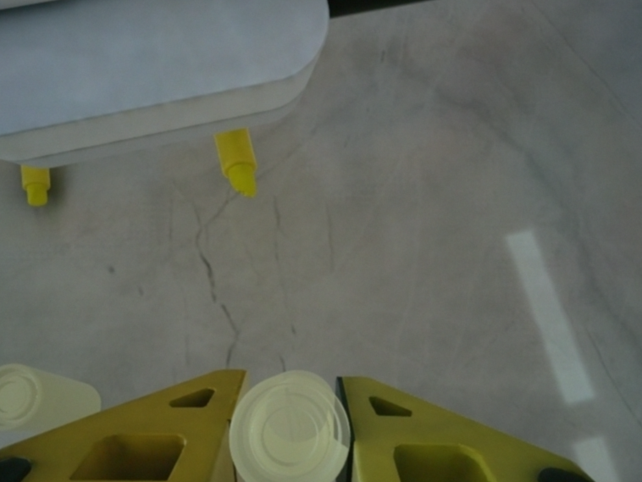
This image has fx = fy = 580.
Input: The yellow marker at (38,195) and the spot at pixel (524,293): distance? Tell me briefly.
Output: Roughly 15.8cm in a straight line.
Input: Camera-to-spot at pixel (111,305) range? Answer in a sentence.
Output: The depth is 18.0cm.
Input: How far away from the viewer does the yellow marker at (38,195) sit? Tell me briefly.
Output: 18.1cm or so.
Input: What's the depth of the spot at pixel (51,350) in this frame? Answer in a sentence.
Output: It's about 17.4cm away.
Input: dist the spot at pixel (600,306) to the spot at pixel (567,215)? Tell me briefly.
Output: Around 3.2cm, point to point.
